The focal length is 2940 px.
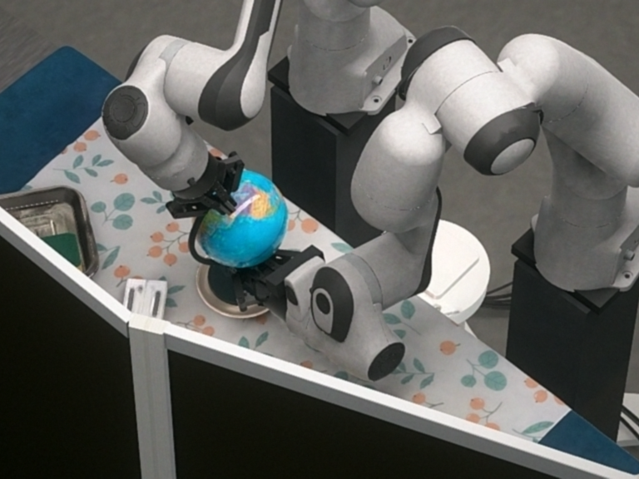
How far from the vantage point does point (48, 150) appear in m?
4.53

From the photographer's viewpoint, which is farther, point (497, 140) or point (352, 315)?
point (352, 315)

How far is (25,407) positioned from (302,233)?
1010 mm

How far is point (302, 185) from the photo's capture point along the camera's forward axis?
4.73 m

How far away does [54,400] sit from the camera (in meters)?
3.42

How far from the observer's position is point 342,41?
14.562ft

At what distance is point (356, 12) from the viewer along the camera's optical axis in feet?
14.44

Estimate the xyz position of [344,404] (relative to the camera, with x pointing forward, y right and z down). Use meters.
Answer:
(3.078, 0.027, 0.173)

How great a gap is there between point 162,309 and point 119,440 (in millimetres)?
991

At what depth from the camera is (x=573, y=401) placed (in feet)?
14.91

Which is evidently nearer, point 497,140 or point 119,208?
point 497,140

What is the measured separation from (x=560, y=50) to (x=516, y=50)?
2.34 inches

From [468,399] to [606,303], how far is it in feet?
0.87

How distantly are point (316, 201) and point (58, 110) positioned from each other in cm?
45.4

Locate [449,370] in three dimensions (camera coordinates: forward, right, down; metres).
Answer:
(4.290, 0.190, 0.191)

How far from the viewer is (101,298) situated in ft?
10.27

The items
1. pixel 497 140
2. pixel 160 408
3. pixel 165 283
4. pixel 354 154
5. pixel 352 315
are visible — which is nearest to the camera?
pixel 160 408

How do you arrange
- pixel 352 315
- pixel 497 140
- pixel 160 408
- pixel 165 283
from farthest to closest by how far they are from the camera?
pixel 165 283 → pixel 352 315 → pixel 497 140 → pixel 160 408

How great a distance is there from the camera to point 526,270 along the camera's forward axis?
14.434 feet

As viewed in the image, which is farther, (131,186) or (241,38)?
(131,186)

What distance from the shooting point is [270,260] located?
4302 millimetres

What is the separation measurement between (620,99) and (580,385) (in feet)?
2.12

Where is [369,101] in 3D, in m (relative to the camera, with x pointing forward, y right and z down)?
(4.561, 0.078, -0.214)
